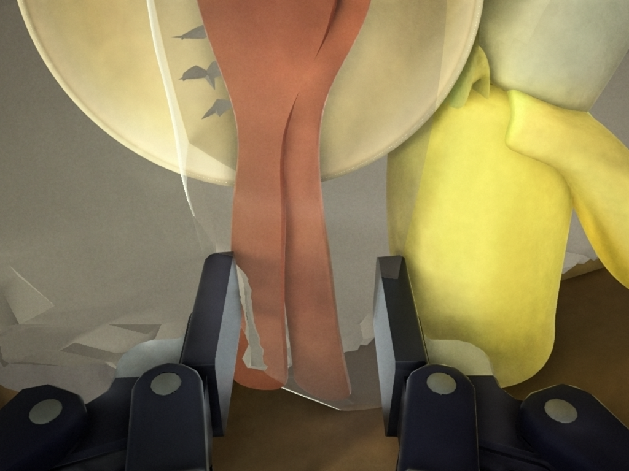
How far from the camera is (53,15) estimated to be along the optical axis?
117 millimetres

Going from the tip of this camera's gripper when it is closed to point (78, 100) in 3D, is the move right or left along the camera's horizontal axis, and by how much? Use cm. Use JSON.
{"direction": "left", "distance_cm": 4.5}

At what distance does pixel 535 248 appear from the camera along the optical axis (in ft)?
0.428

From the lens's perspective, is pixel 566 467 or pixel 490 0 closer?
pixel 566 467

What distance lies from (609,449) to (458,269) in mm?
49

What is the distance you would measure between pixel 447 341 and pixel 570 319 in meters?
0.076

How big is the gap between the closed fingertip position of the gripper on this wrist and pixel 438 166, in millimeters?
44

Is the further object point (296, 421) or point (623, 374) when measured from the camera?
point (296, 421)

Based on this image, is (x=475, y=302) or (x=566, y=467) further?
(x=475, y=302)

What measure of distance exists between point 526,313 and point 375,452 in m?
0.058

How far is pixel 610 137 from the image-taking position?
0.123 m

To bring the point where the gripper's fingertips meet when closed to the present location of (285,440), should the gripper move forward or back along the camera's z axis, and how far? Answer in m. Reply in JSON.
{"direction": "forward", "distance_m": 0.039}

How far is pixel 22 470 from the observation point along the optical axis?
9.2cm

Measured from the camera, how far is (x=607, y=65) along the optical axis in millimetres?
122

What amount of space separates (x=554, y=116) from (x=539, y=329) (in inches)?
1.94

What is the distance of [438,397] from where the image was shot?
10.2 cm

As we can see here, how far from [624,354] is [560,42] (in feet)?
0.273

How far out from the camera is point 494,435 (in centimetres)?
10.3

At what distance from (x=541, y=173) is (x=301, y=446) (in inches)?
4.19

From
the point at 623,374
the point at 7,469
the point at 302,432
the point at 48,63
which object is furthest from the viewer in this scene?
the point at 302,432

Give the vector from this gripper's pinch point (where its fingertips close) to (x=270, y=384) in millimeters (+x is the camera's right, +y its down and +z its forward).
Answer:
(-12, 33, 40)

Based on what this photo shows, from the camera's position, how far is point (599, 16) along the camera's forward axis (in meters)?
0.117

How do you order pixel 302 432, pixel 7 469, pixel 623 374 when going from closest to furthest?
pixel 7 469 → pixel 623 374 → pixel 302 432

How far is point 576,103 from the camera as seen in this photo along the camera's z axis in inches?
4.88

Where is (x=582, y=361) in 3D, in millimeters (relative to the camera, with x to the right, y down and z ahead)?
(69, 33, 161)

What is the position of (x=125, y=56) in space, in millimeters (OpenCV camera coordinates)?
(-41, -39, 134)

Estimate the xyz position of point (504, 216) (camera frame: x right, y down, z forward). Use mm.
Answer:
(39, -4, 127)
